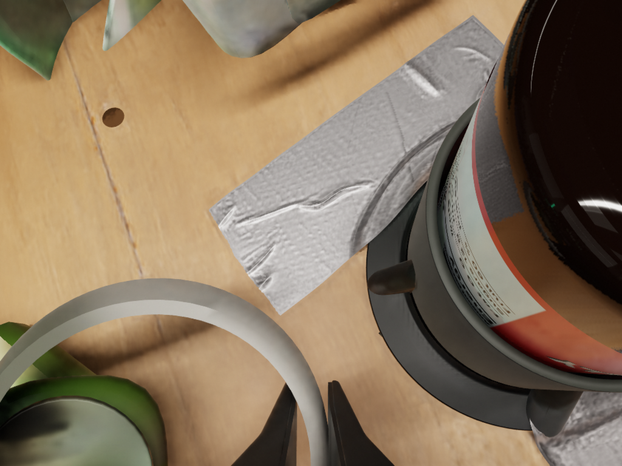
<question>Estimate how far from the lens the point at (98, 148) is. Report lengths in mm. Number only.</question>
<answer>229</answer>
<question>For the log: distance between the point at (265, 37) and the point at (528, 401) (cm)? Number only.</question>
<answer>14.1</answer>
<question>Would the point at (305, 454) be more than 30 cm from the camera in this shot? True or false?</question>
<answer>False</answer>
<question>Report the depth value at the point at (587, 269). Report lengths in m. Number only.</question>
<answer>0.074</answer>
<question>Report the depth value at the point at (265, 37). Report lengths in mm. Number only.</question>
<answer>184</answer>
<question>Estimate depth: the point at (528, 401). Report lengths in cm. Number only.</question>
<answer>18.7</answer>
